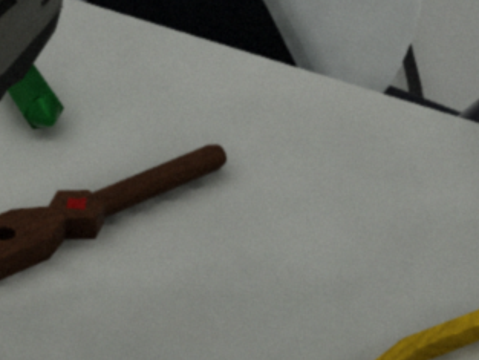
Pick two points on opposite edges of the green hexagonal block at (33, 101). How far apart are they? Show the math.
Actual size ≈ 1.6 cm
Endpoints: (20, 111), (51, 89)
Apparent size = sqrt((51 - 20)^2 + (111 - 89)^2) = 38 px
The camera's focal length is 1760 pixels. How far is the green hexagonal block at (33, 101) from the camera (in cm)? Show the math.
Depth = focal length * actual size / apparent size = 1760 * 1.6 / 38 = 74.1 cm
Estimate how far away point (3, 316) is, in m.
0.626
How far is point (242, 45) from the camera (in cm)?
123.4
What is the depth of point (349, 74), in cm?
121.5
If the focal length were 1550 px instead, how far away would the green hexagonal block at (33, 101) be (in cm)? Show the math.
Depth = focal length * actual size / apparent size = 1550 * 1.6 / 38 = 65.3 cm
